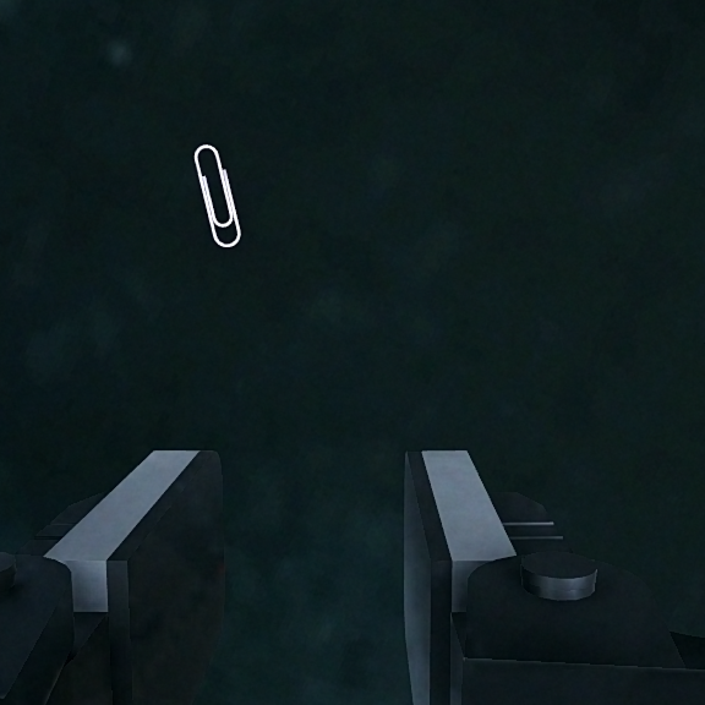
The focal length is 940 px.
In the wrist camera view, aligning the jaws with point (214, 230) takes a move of 3.7 cm left and 3.3 cm up.
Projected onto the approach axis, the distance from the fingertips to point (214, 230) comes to 16.1 cm.
